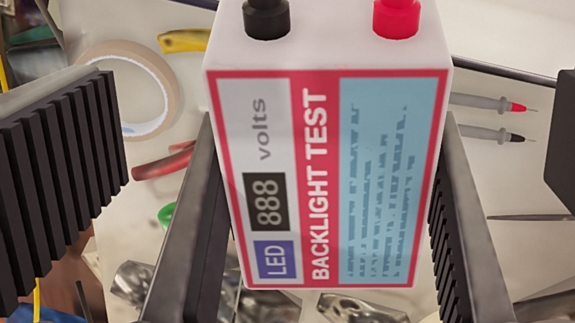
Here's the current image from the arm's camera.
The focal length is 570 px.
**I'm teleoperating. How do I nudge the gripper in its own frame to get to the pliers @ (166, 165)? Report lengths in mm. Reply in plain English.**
154 millimeters to the left, 157 millimeters down and 364 millimeters forward in the hand's frame.

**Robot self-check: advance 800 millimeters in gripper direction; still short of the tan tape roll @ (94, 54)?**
Nope

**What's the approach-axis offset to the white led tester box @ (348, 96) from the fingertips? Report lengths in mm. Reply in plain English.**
21 millimeters.

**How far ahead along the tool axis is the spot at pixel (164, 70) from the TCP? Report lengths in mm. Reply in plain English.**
Something like 352 millimeters.

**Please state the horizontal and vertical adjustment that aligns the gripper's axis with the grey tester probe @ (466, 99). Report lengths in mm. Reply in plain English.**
In the gripper's frame, pointing the fingers straight at the grey tester probe @ (466, 99) calls for a shift of 107 millimeters to the right and 94 millimeters down.

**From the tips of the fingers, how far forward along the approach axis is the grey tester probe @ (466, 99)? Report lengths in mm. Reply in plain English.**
Approximately 364 millimeters.

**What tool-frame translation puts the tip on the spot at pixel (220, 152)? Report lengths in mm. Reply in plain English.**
The fingertips need to go 29 millimeters to the left, 20 millimeters down and 27 millimeters forward.

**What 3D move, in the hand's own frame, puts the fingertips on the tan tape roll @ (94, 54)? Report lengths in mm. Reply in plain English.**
The hand-frame displacement from the fingertips to the tan tape roll @ (94, 54) is 194 millimeters to the left, 54 millimeters down and 342 millimeters forward.

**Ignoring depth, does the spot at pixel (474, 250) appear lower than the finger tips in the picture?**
Yep.

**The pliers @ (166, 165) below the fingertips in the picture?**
Yep.

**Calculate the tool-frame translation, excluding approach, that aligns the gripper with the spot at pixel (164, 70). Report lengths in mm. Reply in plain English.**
To center the spot at pixel (164, 70) on the tool axis, the gripper moves 143 millimeters to the left and 69 millimeters down.

